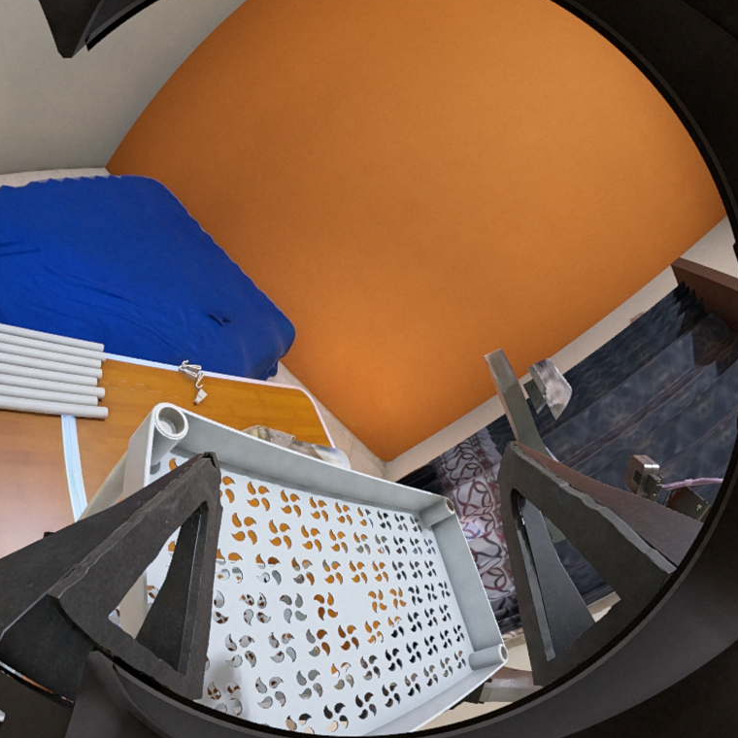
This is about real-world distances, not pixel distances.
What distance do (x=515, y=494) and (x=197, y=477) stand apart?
8.3 cm

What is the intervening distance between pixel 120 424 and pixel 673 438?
5.193 ft

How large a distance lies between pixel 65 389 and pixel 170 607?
481 millimetres

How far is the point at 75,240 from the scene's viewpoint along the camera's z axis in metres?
0.987

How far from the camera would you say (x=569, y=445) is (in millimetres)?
1426

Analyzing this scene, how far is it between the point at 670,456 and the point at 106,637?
59.74 inches

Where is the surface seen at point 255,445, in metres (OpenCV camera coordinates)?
(-0.068, 0.046, 0.212)

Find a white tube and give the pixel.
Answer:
(27, 352)

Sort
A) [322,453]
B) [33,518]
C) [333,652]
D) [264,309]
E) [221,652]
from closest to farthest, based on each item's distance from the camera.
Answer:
[221,652] < [333,652] < [33,518] < [322,453] < [264,309]

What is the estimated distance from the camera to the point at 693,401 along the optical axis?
38.17 inches

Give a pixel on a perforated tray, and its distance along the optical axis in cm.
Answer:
(475, 612), 30.5 cm

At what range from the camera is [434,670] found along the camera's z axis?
0.754 ft

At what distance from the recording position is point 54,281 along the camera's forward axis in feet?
2.804

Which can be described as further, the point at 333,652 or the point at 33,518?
the point at 33,518

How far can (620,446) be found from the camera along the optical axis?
1.210 metres

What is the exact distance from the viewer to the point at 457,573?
336 millimetres

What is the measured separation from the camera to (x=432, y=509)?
1.209ft

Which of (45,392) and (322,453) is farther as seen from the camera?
(322,453)

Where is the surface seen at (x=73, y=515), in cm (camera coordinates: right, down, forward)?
(-35.4, 17.6, 31.7)
